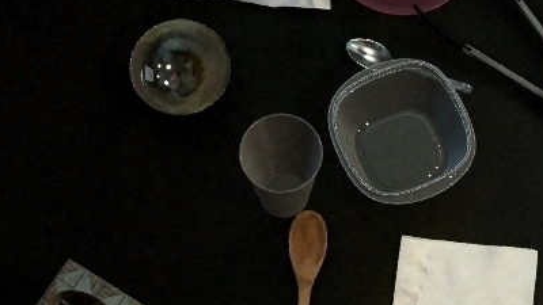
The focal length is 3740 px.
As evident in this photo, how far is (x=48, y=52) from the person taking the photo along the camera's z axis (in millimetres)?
4594

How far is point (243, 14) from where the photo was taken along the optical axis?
4601mm

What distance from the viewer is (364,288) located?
14.739ft

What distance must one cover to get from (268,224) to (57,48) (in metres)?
0.345

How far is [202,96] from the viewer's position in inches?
179.53

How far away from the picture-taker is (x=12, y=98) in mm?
4577

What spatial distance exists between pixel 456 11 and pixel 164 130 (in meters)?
0.388

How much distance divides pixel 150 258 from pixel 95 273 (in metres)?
0.068

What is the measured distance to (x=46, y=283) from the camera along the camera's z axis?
14.781 ft

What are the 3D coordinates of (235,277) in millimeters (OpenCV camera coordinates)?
(-43, 150, 4501)

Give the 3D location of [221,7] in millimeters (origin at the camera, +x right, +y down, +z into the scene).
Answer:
(-61, -179, 4605)

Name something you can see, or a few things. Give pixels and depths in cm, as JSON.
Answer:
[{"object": "tall clear plastic cup", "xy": [280, 180], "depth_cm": 453.4}, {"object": "transparent container", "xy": [405, 107], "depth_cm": 455.6}, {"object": "white napkin", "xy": [482, 286], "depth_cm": 448.5}]

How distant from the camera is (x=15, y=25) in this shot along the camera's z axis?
15.110 ft

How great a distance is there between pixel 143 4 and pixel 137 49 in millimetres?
89

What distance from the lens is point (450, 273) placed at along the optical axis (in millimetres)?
4491
